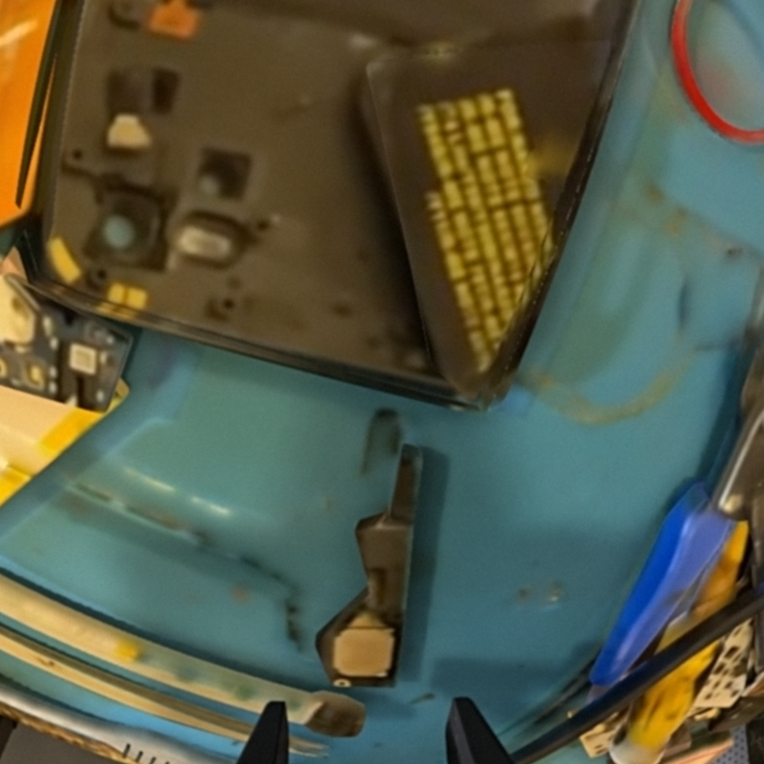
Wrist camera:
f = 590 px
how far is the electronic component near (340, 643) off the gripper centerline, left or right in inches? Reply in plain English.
0.2 in left to line up with the electronic component near (340, 643).
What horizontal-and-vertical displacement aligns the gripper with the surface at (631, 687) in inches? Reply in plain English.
Shift it 2.4 in right and 0.5 in down.
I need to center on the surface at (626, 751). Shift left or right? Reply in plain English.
The answer is right.
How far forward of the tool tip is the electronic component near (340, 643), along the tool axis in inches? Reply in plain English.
Approx. 0.7 in.
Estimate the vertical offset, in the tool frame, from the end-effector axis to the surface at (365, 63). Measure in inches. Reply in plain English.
Just 4.4 in up.
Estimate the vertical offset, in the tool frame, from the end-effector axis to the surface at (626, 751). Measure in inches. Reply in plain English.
A correction of 1.9 in down.
